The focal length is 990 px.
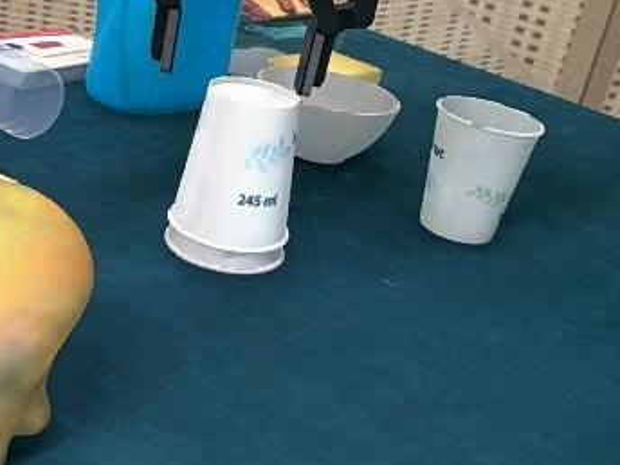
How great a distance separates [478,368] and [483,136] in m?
0.18

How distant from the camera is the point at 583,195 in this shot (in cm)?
85.3

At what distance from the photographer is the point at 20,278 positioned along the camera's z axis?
1.097ft

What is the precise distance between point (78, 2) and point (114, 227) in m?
0.94

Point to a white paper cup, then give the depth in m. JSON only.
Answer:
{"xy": [224, 154], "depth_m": 0.553}

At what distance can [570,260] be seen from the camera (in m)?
0.71

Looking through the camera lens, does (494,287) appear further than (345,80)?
No

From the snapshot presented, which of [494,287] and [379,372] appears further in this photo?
[494,287]

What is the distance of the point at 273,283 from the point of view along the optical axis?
57.6 cm

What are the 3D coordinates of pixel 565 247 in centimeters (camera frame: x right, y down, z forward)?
(18.5, 1.1, 73.2)

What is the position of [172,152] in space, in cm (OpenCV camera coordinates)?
(-10.4, -6.0, 73.7)

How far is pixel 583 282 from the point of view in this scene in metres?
0.68

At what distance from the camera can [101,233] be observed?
0.59m

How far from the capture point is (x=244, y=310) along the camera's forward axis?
53.9 centimetres

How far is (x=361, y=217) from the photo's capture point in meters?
0.70

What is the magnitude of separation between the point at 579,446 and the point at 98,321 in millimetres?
246

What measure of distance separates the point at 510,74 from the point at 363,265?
2.557 feet

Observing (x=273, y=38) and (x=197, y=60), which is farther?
(x=273, y=38)
